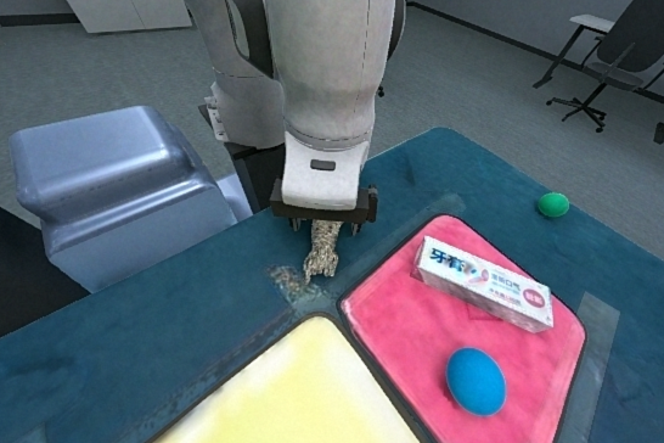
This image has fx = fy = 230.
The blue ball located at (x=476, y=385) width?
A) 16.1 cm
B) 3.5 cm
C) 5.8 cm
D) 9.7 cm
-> C
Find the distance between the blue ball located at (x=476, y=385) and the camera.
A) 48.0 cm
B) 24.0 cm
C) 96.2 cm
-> B
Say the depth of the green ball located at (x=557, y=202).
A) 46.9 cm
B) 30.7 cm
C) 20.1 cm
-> A
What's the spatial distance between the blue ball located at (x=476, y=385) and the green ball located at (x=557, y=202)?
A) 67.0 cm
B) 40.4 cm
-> B
